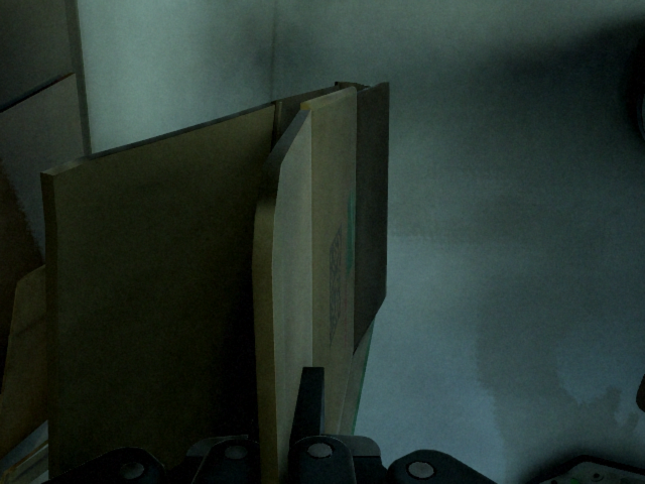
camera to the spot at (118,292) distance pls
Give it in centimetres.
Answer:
~13.2 centimeters
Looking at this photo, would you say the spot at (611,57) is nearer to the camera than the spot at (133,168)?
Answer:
No
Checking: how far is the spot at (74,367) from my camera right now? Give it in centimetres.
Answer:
~12.4 centimeters
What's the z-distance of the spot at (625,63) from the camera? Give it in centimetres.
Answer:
~58.2 centimeters
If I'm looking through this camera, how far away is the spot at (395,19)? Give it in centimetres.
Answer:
~57.6 centimeters
